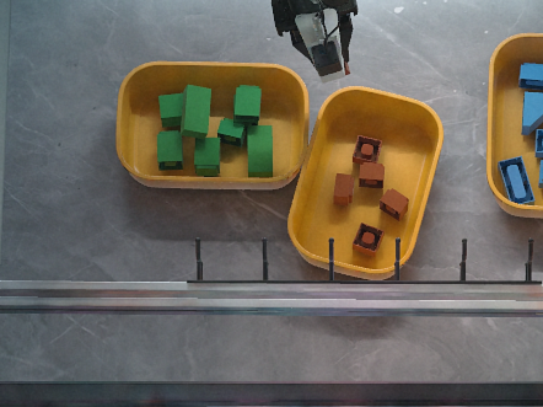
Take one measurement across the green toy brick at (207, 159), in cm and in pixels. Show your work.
True size ~ 4.9 cm
Opposite edges: (207, 137), (207, 175)
Apparent size = 175 - 137 = 38 px
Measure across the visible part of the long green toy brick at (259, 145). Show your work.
True size ~ 6.8 cm
Opposite edges: (259, 125), (259, 177)
Apparent size = 177 - 125 = 52 px
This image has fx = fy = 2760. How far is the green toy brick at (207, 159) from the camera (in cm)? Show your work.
Depth = focal length * true size / apparent size = 2760 * 4.9 / 38 = 355.9 cm
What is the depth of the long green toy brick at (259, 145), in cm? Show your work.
Depth = focal length * true size / apparent size = 2760 * 6.8 / 52 = 360.9 cm
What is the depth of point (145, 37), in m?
3.65
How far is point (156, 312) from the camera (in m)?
3.12
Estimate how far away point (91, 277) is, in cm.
353.5
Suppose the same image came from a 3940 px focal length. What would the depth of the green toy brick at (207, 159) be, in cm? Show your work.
Depth = focal length * true size / apparent size = 3940 * 4.9 / 38 = 508.1 cm
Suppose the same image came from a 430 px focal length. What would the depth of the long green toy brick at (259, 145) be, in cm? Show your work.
Depth = focal length * true size / apparent size = 430 * 6.8 / 52 = 56.2 cm
